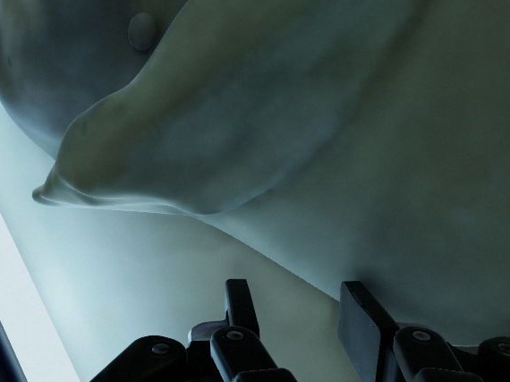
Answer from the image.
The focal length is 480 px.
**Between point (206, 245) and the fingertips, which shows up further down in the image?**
The fingertips

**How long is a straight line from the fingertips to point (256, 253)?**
3.8 centimetres

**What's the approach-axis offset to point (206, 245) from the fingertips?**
5.4 centimetres

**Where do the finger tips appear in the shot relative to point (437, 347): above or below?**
Above

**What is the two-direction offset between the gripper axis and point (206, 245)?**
Left: 2.9 centimetres; up: 0.4 centimetres

